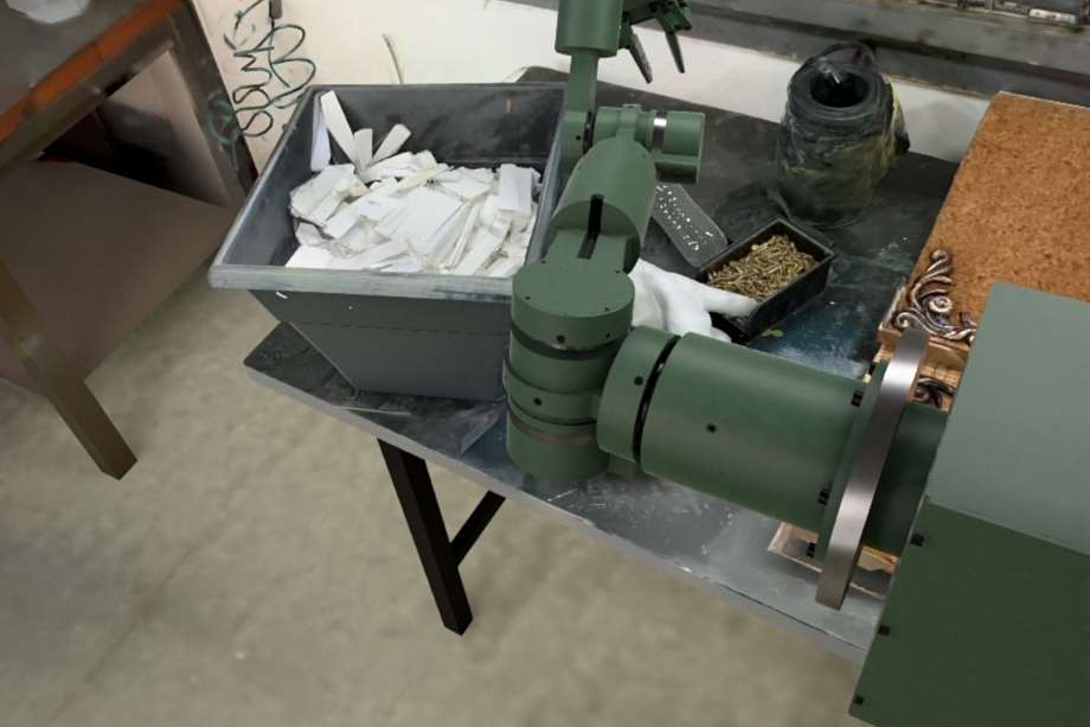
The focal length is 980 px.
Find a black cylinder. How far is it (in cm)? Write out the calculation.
Position in the image: (853, 151)
Edge pixels: (829, 225), (861, 42)
Apparent span = √((861 - 829)² + (225 - 42)²) = 186 px
True span ≈ 25.3 cm
Distance = focal length · true span / apparent span = 980 · 25.3 / 186 = 133.3 cm
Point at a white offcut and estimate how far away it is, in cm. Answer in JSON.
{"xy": [431, 222], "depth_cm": 122.3}
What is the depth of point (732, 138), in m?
1.595
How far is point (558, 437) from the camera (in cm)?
72.2
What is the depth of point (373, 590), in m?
2.279
